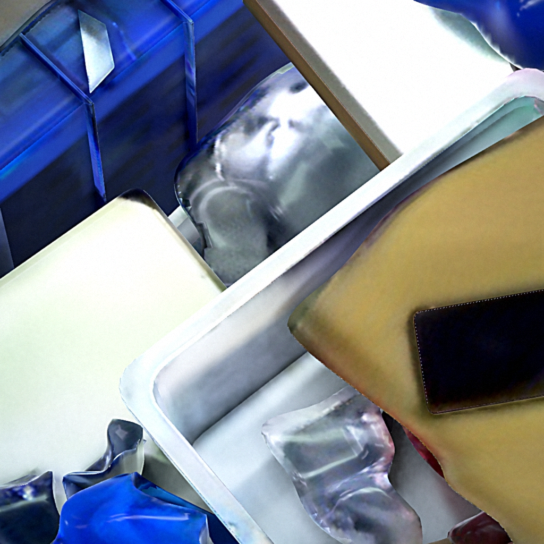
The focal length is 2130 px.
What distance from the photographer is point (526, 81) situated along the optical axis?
1760 mm

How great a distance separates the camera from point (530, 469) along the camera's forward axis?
1639 millimetres

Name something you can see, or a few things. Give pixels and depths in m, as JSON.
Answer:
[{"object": "black phone", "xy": [482, 345], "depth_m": 1.692}]

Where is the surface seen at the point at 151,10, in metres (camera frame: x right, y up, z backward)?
(-0.121, 0.263, -2.140)

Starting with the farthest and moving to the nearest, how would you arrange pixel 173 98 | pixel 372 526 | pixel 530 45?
pixel 173 98
pixel 530 45
pixel 372 526

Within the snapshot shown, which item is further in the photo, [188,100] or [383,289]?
[188,100]

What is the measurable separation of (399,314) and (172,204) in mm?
800

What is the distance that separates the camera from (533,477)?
5.351 feet

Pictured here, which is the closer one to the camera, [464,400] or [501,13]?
[464,400]

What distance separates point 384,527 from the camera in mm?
1685

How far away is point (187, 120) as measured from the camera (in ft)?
7.637

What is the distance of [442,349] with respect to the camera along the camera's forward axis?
5.572ft

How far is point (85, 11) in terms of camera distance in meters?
2.138

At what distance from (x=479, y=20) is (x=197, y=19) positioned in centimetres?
36.9

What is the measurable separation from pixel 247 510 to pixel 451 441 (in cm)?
18.8

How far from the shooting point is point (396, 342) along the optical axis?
1714 mm

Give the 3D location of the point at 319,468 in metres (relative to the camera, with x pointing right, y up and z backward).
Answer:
(0.038, -0.159, -1.723)

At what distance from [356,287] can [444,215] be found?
92mm
